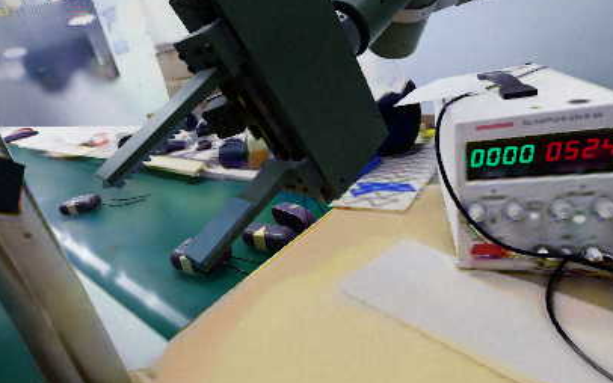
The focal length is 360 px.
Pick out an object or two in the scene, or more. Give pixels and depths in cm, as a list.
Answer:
- white sheet [476, 302]: 35.3 cm
- white bench power supply [557, 187]: 34.2 cm

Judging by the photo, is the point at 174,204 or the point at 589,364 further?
the point at 174,204

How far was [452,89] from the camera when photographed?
466 millimetres

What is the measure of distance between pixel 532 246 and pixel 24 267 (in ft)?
1.412

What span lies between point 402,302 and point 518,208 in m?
0.139

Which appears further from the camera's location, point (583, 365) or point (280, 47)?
point (583, 365)

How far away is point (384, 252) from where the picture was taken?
1.480 ft

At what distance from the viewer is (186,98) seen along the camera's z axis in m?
0.175

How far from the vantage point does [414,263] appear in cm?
42.2

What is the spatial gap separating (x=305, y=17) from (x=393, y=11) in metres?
0.089

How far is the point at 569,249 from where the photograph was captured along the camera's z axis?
0.363m

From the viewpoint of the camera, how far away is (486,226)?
37.3 cm

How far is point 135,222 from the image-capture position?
2.728 feet

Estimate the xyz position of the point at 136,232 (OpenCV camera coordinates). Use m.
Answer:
(-0.376, 0.091, 0.775)

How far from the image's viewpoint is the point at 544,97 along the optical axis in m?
0.359

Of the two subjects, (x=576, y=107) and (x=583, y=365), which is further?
(x=576, y=107)

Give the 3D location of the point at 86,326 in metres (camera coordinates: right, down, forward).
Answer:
(-0.167, 0.102, 0.266)

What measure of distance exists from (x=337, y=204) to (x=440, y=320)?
0.284 metres
